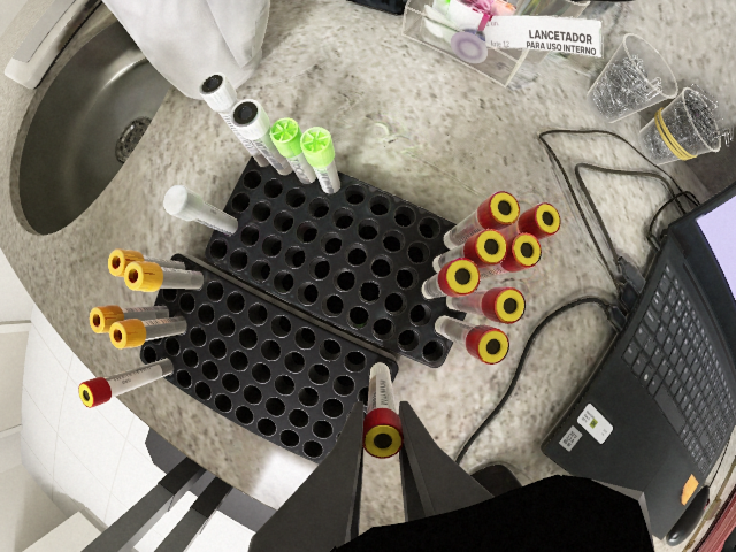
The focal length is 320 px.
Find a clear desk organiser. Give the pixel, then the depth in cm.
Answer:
(492, 56), 20.8 cm

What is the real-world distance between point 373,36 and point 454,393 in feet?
1.044

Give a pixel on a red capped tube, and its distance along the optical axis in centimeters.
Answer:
(94, 392), 11.7 centimeters

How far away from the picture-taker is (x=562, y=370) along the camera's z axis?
0.223 meters

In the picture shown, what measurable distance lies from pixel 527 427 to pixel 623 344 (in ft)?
0.363

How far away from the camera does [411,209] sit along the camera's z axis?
0.207 meters

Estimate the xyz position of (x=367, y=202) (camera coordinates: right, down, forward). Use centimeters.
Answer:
(0.0, -4.8, 20.7)

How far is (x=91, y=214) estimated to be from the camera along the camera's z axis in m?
0.231

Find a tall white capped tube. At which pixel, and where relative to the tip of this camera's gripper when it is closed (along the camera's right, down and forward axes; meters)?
(243, 114), offset (-0.062, -0.129, 0.004)

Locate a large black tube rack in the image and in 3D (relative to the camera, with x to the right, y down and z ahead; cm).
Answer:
(323, 239), at (-3.0, -2.4, 21.2)

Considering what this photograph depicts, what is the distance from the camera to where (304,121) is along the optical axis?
234 mm

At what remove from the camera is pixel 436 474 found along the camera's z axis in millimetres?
71

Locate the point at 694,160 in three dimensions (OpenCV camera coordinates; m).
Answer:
(0.392, -0.139, 0.219)

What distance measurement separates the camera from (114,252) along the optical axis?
13.8cm

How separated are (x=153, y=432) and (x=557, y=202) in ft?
4.194

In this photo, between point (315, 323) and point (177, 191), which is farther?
point (315, 323)

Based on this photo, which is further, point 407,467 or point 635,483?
point 635,483

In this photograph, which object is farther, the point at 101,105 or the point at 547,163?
the point at 101,105

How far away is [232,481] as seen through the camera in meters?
0.219

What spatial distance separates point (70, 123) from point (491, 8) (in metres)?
0.661

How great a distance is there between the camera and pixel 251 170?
208 mm
